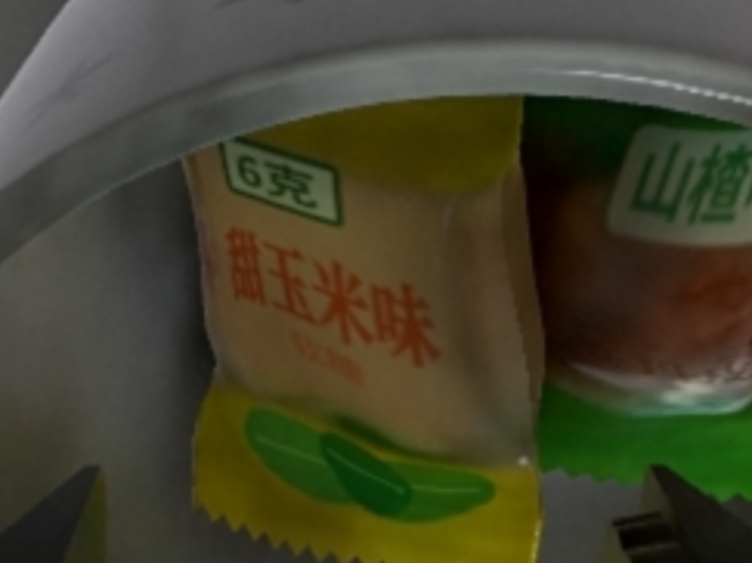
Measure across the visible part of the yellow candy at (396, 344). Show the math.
Physical span ≈ 2.5 cm
Edge pixels: (213, 349), (544, 340)
Span in pixels = √((544 - 213)² + (349 - 340)²) = 331 px
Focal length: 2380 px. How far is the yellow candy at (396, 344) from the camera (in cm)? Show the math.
Distance from the camera = focal length · physical span / span in pixels = 2380 · 2.5 / 331 = 18.0 cm
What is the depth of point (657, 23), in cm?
11.8
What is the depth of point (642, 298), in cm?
16.9
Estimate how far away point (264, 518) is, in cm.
17.9
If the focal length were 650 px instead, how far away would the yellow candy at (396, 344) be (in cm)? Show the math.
Distance from the camera = focal length · physical span / span in pixels = 650 · 2.5 / 331 = 4.9 cm
